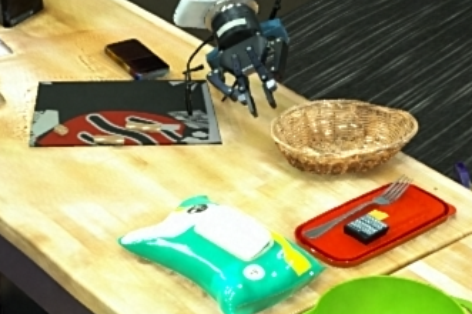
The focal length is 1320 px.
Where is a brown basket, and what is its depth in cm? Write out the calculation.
Pixel: (338, 126)
Endpoints: (272, 137), (412, 137)
Apparent size = 412 − 272 = 140 px
Real size ≈ 20.9 cm
Depth = focal length × real size / apparent size = 1320 × 20.9 / 140 = 197.1 cm
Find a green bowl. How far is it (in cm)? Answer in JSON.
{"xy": [361, 300], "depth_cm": 166.0}
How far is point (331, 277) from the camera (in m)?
1.800
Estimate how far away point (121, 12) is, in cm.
250.4
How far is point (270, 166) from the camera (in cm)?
204.0
